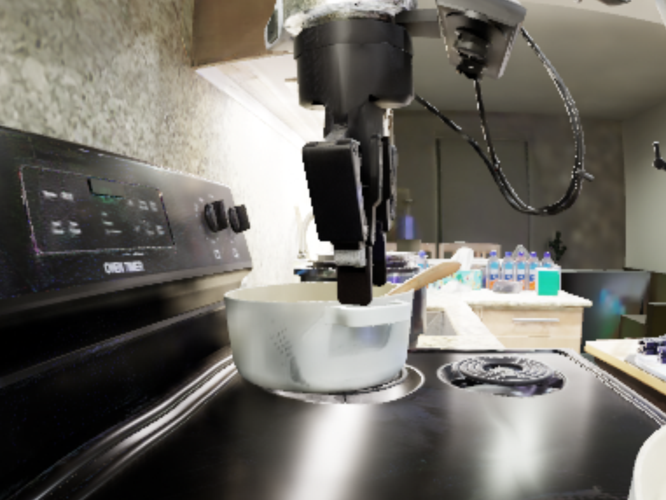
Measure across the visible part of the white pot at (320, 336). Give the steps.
Physical span ≈ 21.5 cm
Edges: (229, 337), (408, 337)
Span in the image = 408 − 229 = 179 px
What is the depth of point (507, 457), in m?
0.35
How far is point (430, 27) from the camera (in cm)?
23.3
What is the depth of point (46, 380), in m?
0.34
